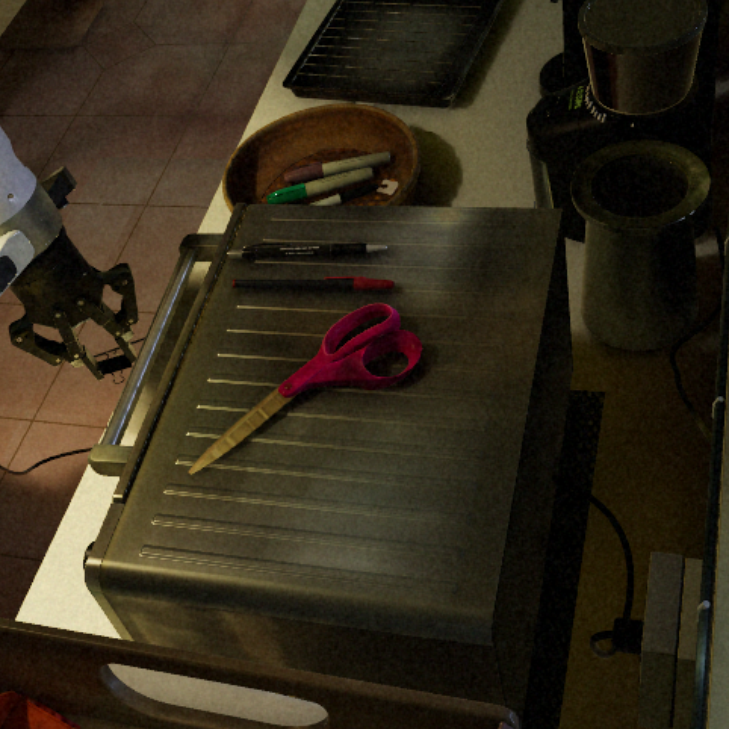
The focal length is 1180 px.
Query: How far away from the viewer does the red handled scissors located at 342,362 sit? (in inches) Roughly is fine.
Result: 37 inches
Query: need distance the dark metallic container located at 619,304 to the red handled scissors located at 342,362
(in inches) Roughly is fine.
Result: 15 inches
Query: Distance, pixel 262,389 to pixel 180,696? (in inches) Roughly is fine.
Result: 12 inches
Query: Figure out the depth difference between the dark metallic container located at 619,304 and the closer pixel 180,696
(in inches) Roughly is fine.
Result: 19 inches
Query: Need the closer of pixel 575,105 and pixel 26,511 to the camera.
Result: Pixel 575,105
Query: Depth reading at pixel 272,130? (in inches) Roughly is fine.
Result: 60 inches
